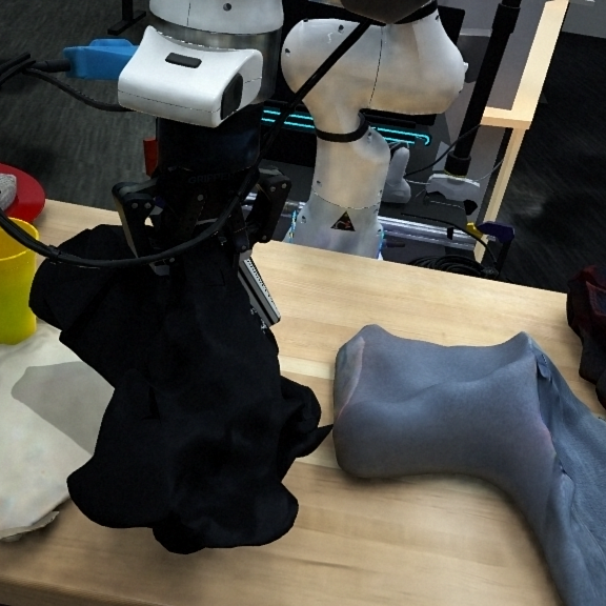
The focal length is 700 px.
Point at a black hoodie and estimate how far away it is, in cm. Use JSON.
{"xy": [197, 442], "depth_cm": 49.2}
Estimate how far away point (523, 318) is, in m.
0.962
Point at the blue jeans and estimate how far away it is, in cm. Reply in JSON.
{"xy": [423, 426], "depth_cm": 65.8}
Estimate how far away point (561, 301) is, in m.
1.011
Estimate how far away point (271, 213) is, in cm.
56.6
